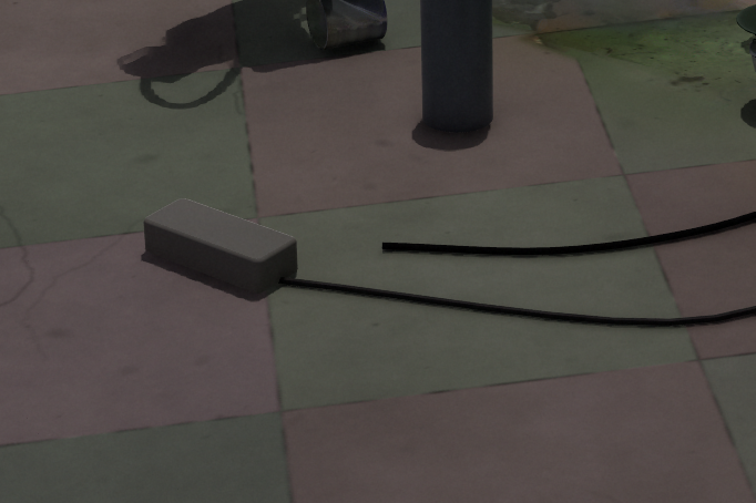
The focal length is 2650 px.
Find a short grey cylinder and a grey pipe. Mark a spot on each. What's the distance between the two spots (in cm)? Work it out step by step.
Short grey cylinder: pixel (327, 27), depth ≈ 239.2 cm
Grey pipe: pixel (469, 53), depth ≈ 221.5 cm
Gap across the image ≈ 10.4 cm
Depth gap = 239.2 - 221.5 = 17.7 cm
Straight-line distance = √(gap across the image² + depth gap²) = √(10.4² + 17.7²) = 20.5 cm
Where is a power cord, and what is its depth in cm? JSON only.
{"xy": [716, 226], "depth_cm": 205.1}
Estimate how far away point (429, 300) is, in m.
1.984
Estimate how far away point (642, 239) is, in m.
2.040
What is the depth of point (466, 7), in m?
2.197
